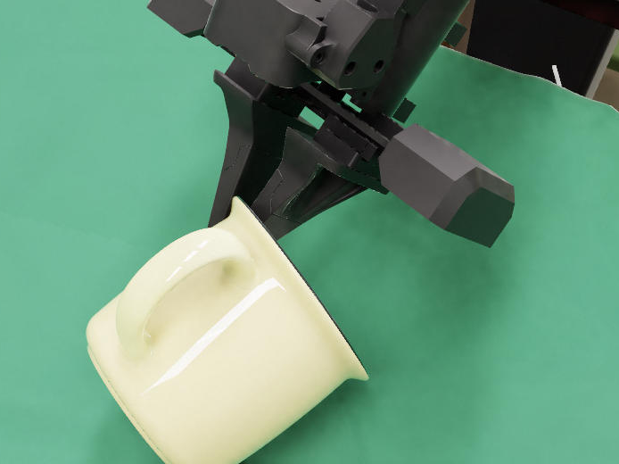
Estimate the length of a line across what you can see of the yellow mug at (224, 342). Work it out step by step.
True size ≈ 8.7 cm
Edge pixels: (126, 414), (308, 283)
Apparent size = √((308 − 126)² + (414 − 283)²) = 224 px
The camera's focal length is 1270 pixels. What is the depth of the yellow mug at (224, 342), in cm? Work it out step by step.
Distance from the camera = focal length × true size ÷ apparent size = 1270 × 8.7 ÷ 224 = 49.3 cm
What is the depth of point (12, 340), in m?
0.601
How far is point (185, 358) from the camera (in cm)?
49.4
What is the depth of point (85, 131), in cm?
67.9
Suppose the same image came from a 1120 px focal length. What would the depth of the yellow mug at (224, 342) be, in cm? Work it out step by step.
Distance from the camera = focal length × true size ÷ apparent size = 1120 × 8.7 ÷ 224 = 43.5 cm
